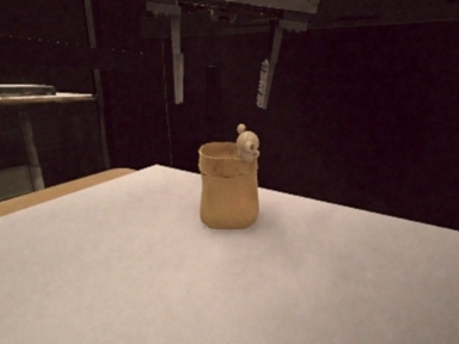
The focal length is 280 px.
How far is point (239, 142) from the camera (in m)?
0.27
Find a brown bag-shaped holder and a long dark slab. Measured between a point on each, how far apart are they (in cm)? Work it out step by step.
Brown bag-shaped holder: pixel (231, 212), depth: about 28.1 cm
Long dark slab: pixel (20, 92), depth: about 111.8 cm
Offset in the image plane: about 94.7 cm
Depth offset = 111.8 - 28.1 = 83.7 cm
Straight-line distance = sqrt(offset in the image plane^2 + depth offset^2) = sqrt(94.7^2 + 83.7^2) = 126.4 cm
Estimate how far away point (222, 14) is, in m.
0.27
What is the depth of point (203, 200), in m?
0.28
